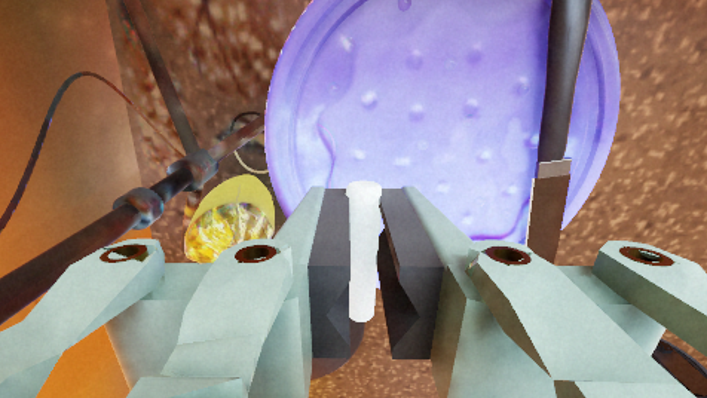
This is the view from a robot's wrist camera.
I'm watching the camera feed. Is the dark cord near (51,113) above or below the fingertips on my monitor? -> In the picture, the dark cord near (51,113) is above the fingertips.
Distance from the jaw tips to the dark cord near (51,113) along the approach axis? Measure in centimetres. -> Roughly 15.0 cm.
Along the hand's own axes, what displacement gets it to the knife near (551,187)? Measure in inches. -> Move the gripper 5.1 in right, 0.8 in down and 4.6 in forward.
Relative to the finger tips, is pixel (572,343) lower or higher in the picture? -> Pixel (572,343) is lower in the picture.
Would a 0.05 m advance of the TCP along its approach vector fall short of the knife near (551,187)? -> Yes.
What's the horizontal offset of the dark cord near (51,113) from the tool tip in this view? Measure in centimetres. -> Around 21.7 cm left.
